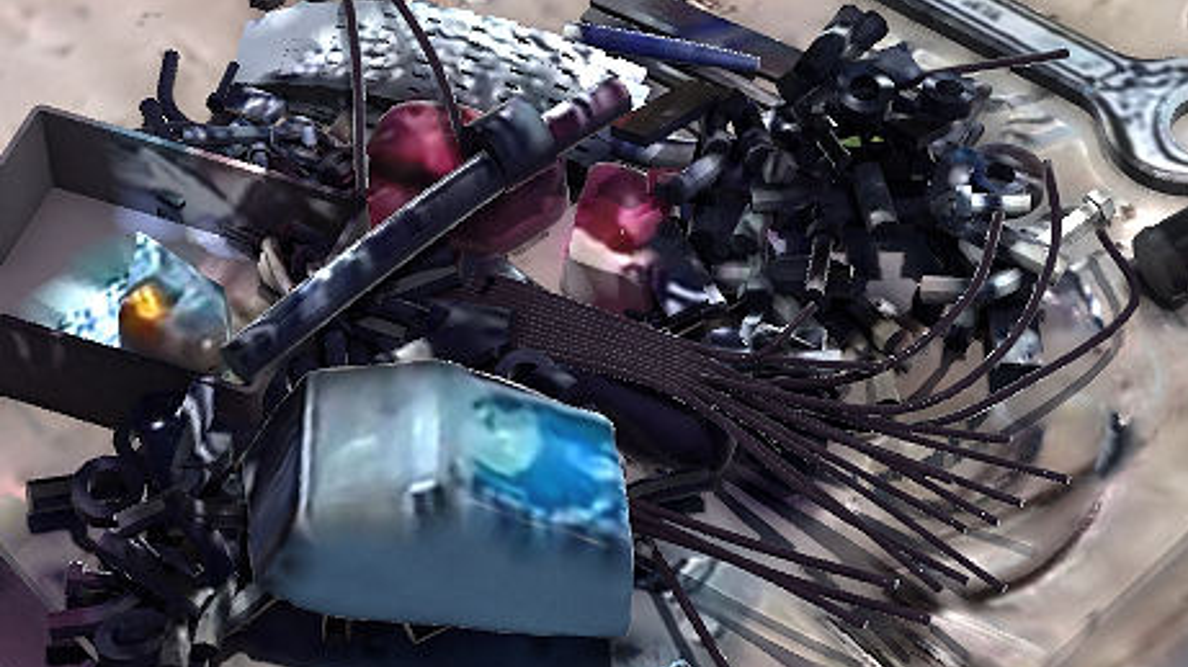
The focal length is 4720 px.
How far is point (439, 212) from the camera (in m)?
1.92
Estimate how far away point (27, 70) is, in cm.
207.2
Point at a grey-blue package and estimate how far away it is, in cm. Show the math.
Location: (395, 449)
Edge pixels: (242, 474), (628, 510)
Span in the image = sqrt((628 - 242)^2 + (510 - 474)^2) = 388 px
Real span: about 15.4 cm
Distance = focal length * real span / span in the image = 4720 * 15.4 / 388 = 187.3 cm
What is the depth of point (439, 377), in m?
1.84
